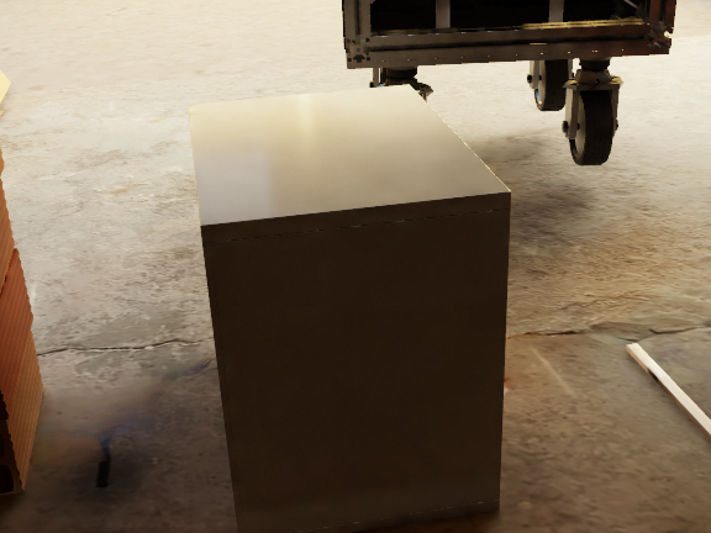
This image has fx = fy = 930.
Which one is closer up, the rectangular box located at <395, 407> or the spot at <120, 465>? the rectangular box located at <395, 407>
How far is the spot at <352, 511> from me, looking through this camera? about 845mm
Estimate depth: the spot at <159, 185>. about 1743mm
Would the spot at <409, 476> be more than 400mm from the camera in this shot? yes
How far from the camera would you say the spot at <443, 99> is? about 2207mm
